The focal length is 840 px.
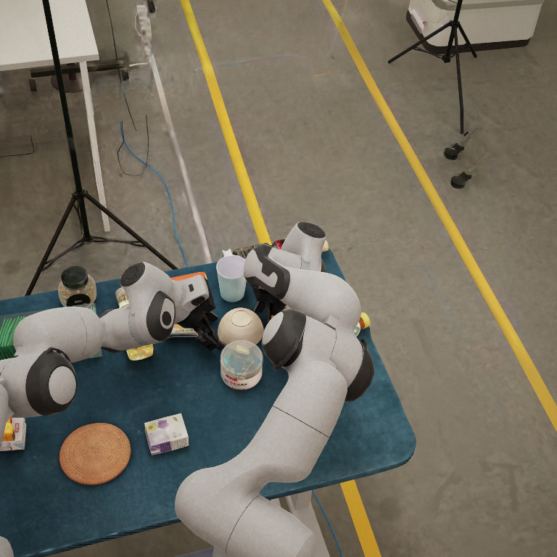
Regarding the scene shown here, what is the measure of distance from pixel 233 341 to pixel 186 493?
70.9 cm

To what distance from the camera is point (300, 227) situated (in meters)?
1.895

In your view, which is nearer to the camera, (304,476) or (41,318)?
(304,476)

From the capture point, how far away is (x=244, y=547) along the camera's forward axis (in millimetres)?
1339

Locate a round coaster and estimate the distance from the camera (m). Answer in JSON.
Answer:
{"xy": [96, 442], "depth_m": 1.877}

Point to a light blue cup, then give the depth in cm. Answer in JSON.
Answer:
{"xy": [226, 270], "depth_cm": 218.4}

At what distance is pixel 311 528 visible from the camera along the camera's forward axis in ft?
8.618

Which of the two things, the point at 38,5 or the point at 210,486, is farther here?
the point at 38,5

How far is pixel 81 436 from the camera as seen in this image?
188.6 cm

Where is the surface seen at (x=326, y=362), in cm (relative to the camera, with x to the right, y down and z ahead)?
(8.4, 14.7, 145.7)

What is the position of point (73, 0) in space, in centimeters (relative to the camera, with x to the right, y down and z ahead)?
(-75.6, -102.7, 309.0)

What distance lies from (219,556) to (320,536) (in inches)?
47.65

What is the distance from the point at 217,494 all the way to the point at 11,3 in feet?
7.649

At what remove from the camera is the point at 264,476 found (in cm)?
137.7

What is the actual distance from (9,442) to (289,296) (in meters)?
0.713

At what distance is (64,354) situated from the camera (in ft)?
5.036

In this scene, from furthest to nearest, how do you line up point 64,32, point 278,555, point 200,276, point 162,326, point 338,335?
point 64,32 → point 200,276 → point 162,326 → point 338,335 → point 278,555

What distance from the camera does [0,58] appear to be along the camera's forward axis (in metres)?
2.821

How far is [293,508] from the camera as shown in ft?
8.760
